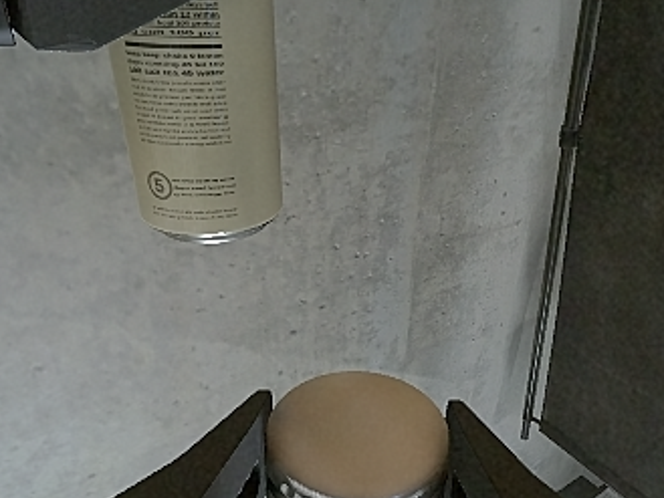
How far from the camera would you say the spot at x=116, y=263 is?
The depth is 0.621 m.
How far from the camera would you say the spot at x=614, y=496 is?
The depth is 1.642 m.
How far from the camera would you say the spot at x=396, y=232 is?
The depth is 0.840 m.
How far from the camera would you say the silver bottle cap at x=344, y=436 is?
The depth is 0.103 m.
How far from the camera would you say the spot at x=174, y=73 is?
The depth is 0.209 m.
